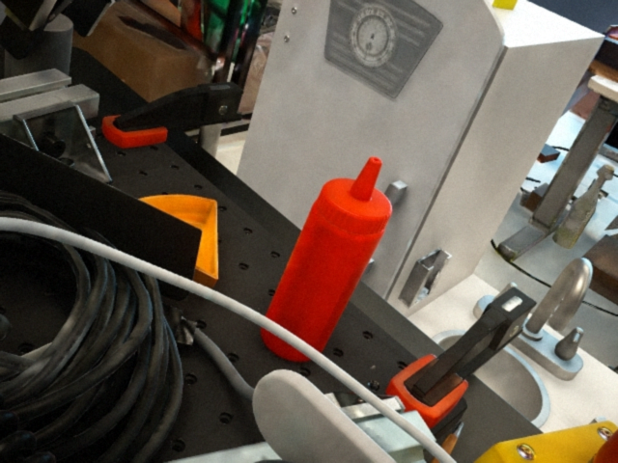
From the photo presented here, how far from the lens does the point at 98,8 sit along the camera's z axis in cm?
46.9

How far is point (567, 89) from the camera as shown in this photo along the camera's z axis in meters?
0.789

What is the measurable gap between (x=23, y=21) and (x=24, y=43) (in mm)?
40

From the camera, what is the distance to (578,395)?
0.816 meters

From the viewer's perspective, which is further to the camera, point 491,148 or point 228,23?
point 228,23

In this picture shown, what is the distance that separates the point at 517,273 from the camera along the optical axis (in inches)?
75.99

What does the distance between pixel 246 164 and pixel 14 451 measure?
647 millimetres

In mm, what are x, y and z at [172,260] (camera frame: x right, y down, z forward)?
(-61, 13, 287)

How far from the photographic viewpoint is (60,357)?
23.5 cm

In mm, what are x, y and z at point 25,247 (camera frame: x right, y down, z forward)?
(-145, 8, 328)

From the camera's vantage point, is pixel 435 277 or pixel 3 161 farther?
pixel 435 277

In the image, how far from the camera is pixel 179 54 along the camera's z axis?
6.264 feet

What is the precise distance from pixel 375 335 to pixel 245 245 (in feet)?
0.309

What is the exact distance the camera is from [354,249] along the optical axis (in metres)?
0.277

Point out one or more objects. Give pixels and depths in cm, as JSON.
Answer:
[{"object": "red squeeze bottle", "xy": [315, 298], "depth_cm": 29.2}]

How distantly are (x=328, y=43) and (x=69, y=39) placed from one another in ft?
1.007

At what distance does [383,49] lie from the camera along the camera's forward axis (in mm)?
640

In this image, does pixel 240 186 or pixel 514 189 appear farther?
pixel 514 189
